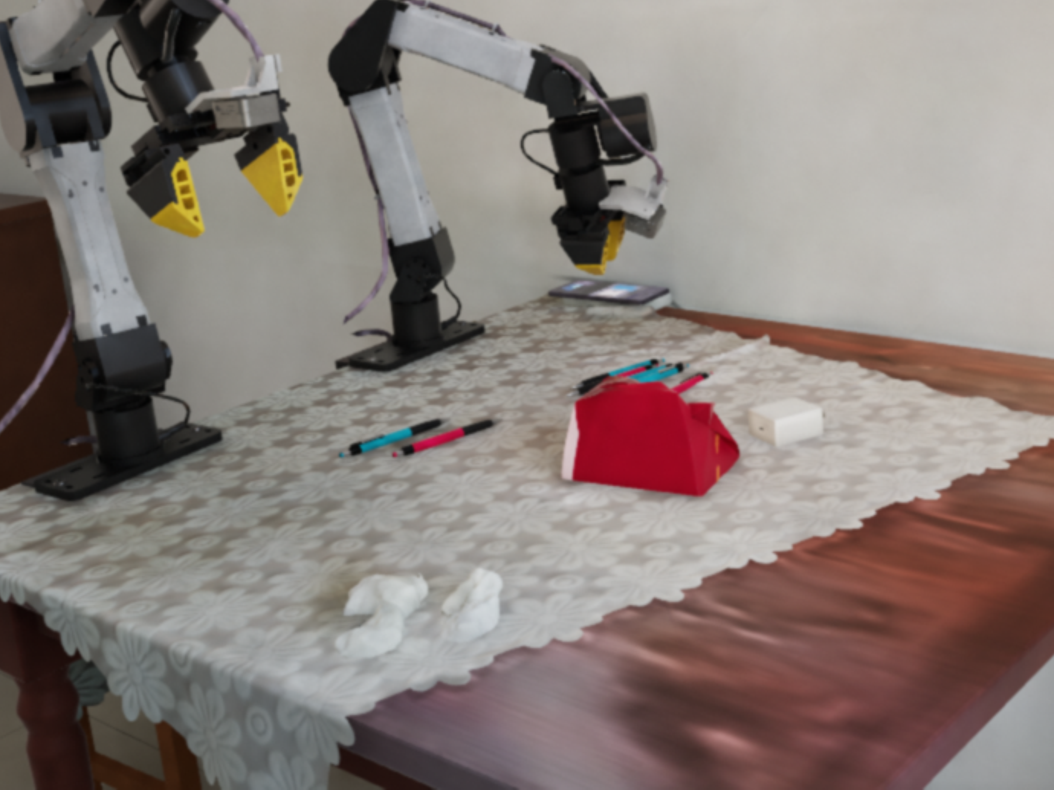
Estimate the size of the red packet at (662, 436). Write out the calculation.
True span ~ 16.4 cm
Endpoints: (570, 425), (737, 446)
Span in the image = sqrt((737 - 570)**2 + (446 - 425)**2) = 168 px
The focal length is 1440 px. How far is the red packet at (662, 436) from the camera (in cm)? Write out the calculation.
Depth = focal length * true span / span in the image = 1440 * 16.4 / 168 = 140.6 cm
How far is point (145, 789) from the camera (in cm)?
203.5
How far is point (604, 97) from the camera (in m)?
1.792
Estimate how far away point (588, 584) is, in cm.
117.7
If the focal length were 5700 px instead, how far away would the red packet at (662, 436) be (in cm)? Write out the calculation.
Depth = focal length * true span / span in the image = 5700 * 16.4 / 168 = 556.4 cm
